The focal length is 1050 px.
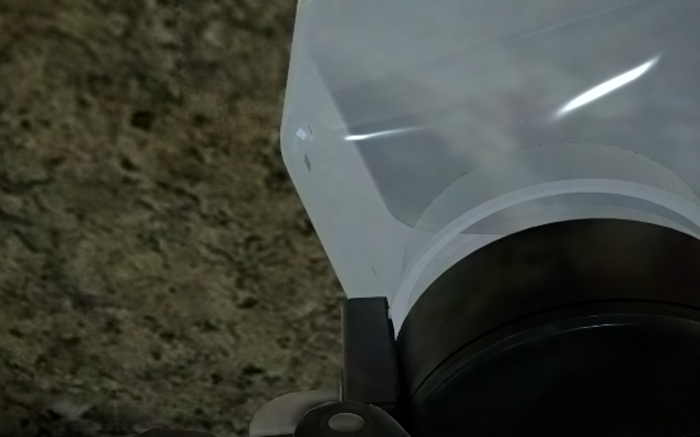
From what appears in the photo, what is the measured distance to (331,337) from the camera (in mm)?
391

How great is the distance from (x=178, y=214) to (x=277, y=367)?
7.7cm

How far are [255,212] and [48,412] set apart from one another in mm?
125

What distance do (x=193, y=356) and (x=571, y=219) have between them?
0.280 m

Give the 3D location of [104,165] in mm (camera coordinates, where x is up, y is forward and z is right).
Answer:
(18, 347, -82)

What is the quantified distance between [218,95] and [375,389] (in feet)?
0.712

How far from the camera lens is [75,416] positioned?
409mm

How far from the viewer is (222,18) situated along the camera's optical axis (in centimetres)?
32.0

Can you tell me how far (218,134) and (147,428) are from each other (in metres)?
0.137

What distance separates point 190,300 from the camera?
38.0 cm

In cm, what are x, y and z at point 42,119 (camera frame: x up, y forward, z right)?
(3.2, 33.7, -9.9)

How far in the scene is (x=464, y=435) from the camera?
128 mm

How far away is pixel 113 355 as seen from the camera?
393mm

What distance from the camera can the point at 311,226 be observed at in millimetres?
363

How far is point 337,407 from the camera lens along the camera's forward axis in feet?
0.399

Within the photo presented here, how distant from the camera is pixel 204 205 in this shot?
0.357 meters

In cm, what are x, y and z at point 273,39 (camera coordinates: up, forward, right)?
(5.5, 32.4, -2.4)
